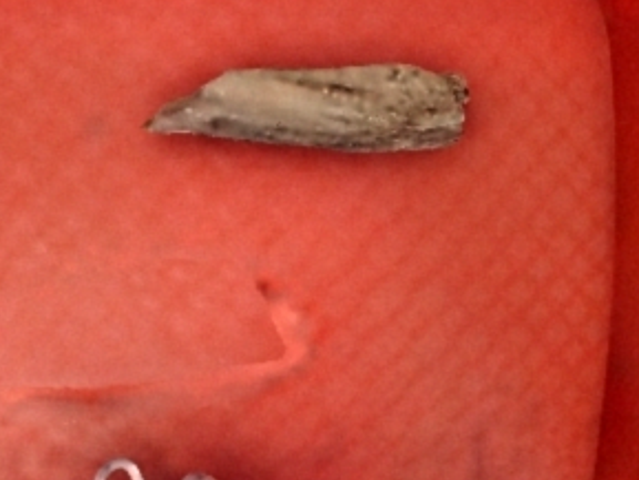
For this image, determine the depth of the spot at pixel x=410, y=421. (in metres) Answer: around 0.168m
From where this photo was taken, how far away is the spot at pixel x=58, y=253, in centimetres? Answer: around 14.8cm
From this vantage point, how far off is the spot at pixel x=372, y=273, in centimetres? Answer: around 16.1cm
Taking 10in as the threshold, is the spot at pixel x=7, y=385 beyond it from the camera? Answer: nope
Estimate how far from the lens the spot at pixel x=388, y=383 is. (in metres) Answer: around 0.165m
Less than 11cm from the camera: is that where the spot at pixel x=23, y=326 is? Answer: nope
